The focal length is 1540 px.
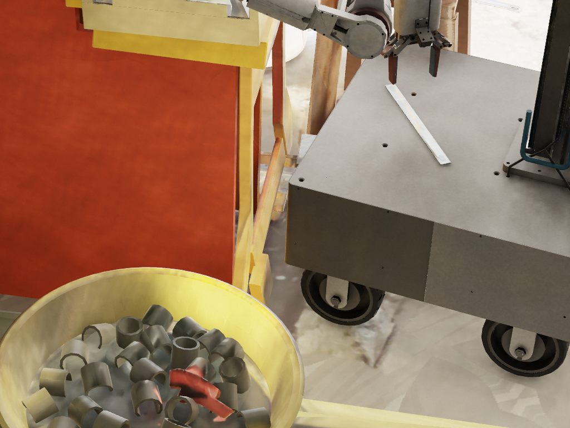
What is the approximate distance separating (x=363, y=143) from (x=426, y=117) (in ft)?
0.513

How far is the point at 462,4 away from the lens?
3.468 m

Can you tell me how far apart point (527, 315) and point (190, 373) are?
3.164 feet

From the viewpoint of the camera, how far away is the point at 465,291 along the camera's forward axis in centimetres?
281.3

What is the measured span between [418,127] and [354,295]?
35.2 cm

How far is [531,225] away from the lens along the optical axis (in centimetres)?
274.6

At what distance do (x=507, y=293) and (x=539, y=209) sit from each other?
162 millimetres

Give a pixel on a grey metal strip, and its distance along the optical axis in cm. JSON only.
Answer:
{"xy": [429, 137], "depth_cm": 293.7}

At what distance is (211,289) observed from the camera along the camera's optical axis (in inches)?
83.68

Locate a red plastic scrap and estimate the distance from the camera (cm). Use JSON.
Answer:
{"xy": [209, 396], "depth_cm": 199.2}

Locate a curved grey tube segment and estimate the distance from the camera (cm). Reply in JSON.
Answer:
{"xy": [139, 394], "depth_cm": 198.5}

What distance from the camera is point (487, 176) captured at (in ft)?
9.363

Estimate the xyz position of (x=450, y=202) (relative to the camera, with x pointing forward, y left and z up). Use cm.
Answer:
(279.0, -30.1, 2.2)

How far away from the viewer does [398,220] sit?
277.2 centimetres

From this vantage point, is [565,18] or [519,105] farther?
[519,105]

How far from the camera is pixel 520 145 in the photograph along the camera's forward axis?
291.1 centimetres

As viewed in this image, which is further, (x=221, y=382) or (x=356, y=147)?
(x=356, y=147)

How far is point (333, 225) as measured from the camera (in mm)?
2835

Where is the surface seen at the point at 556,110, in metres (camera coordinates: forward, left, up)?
(2.764, -0.488, 0.187)

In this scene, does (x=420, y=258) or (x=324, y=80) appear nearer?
(x=420, y=258)
